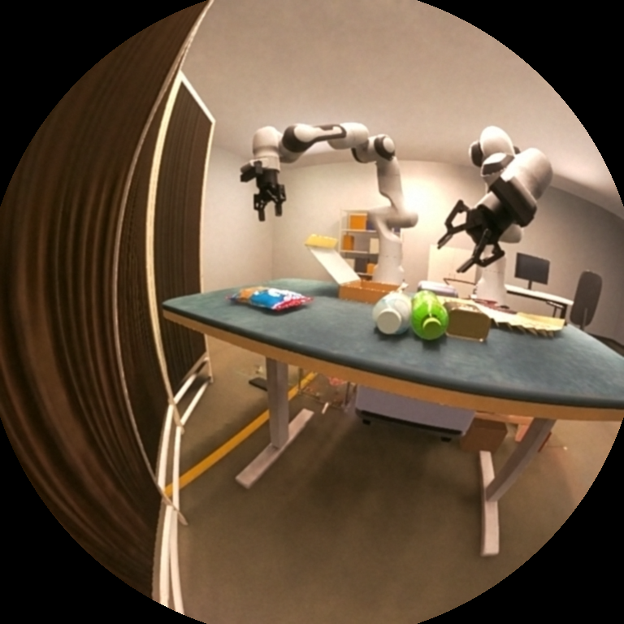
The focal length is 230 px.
**How far do you reckon the clear bottle at pixel x=390, y=302 is from the open cardboard box at pixel x=326, y=258 in centimetres?**
They're about 40.2 centimetres apart.

**Say the depth of the open cardboard box at pixel x=326, y=258. (Unit: centimetres)**
About 72.5 centimetres.

**What's the straight distance from the green drink bottle at pixel x=426, y=305 over to point x=175, y=519 in centimetres?**
approx 90.0 centimetres

